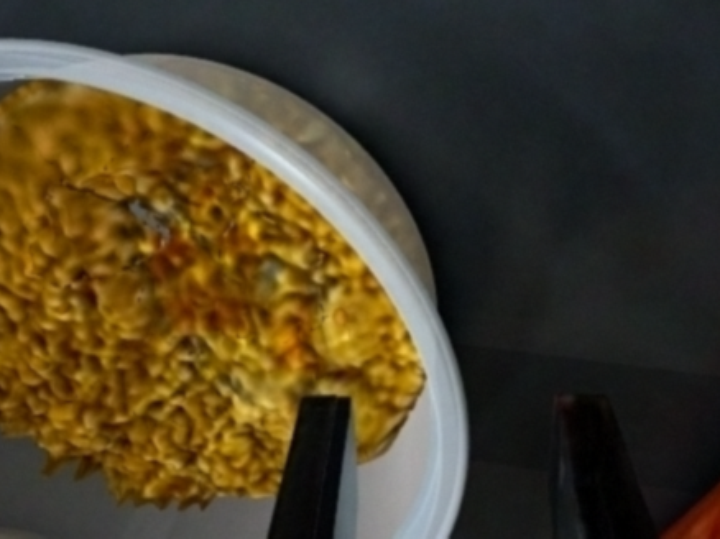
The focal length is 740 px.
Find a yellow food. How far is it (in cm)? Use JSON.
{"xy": [99, 342], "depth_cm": 14.8}
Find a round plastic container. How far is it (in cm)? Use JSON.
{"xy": [369, 206], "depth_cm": 11.5}
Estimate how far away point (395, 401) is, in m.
0.147
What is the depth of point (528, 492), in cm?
16.2
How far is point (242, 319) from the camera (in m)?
0.146
